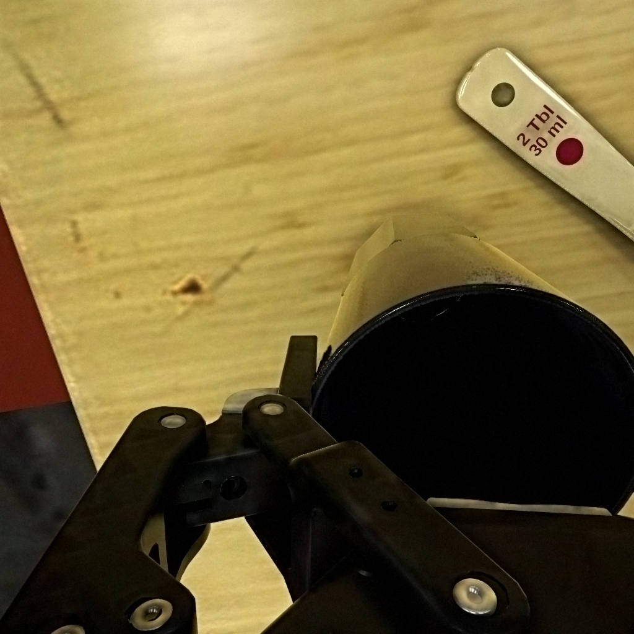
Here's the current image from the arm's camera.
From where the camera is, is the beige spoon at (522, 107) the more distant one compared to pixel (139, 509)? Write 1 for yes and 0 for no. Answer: 1
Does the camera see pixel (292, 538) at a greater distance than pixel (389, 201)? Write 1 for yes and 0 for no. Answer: 0
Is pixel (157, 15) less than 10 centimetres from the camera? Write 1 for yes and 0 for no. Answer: 0
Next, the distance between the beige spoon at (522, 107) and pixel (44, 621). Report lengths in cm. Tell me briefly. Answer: 23.6 centimetres or so.
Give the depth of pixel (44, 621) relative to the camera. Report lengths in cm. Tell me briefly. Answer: About 7.1 centimetres from the camera.
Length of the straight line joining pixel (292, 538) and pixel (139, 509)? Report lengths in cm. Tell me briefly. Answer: 2.8 centimetres or so.
